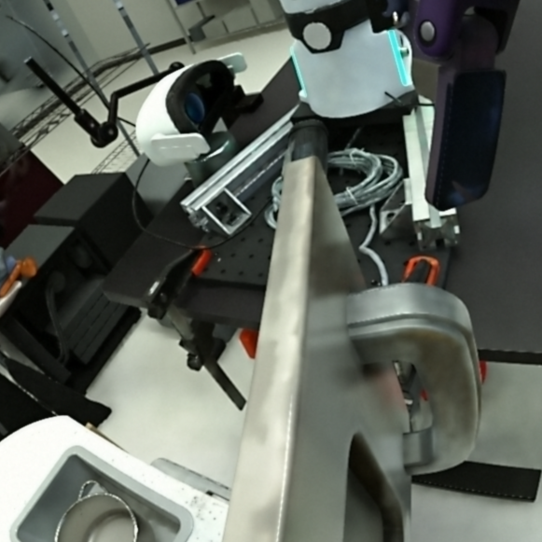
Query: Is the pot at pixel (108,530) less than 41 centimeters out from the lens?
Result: nope
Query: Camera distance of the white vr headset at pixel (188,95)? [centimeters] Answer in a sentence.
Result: The photo places the white vr headset at pixel (188,95) at a depth of 65.7 centimeters.
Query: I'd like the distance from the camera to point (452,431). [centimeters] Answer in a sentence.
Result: The z-distance from the camera to point (452,431) is 14.9 centimeters.
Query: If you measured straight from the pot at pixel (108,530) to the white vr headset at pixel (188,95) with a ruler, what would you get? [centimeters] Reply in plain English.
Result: Straight-line distance, the pot at pixel (108,530) to the white vr headset at pixel (188,95): 65.0 centimeters.
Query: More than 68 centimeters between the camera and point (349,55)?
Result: nope
